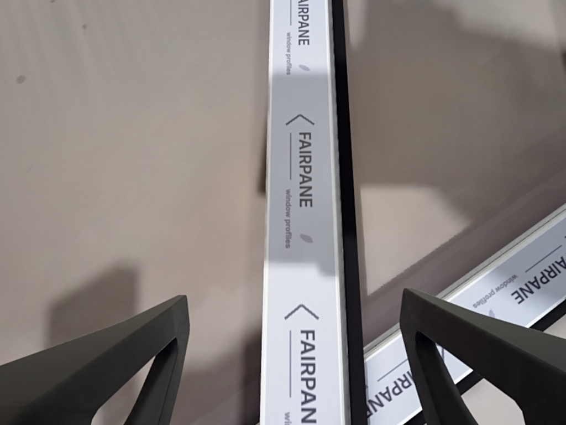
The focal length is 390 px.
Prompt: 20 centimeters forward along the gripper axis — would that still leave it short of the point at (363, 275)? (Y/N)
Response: N

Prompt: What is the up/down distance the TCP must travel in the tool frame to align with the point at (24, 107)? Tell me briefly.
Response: 4.5 centimeters up.

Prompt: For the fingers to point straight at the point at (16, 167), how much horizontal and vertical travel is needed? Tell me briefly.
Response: 17.8 centimeters left and 1.0 centimeters up, then it's aligned.

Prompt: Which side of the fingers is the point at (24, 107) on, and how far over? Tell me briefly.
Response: Close to 18.2 centimeters left.

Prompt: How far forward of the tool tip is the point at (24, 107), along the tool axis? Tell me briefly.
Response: Approximately 17.1 centimeters.

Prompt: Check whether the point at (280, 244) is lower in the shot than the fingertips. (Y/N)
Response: N.

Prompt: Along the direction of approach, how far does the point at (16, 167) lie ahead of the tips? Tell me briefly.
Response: Around 14.3 centimeters to go.

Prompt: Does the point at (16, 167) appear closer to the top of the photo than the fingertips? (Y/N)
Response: Y.

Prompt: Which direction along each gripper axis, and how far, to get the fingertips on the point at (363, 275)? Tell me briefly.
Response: Go 4.5 centimeters right, 4.5 centimeters down and 9.9 centimeters forward.

